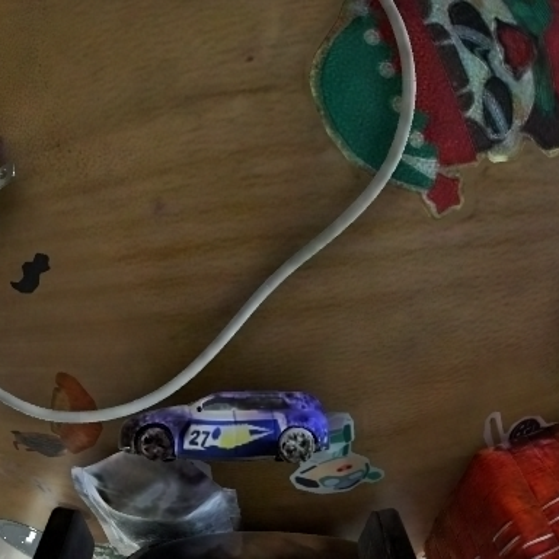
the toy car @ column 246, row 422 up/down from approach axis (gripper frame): 2.0 centimeters up
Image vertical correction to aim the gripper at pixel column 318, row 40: up
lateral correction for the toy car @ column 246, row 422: 0.7 centimeters to the right
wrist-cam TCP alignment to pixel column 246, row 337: 0.7 centimeters to the right, 3.7 centimeters up
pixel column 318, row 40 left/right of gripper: right
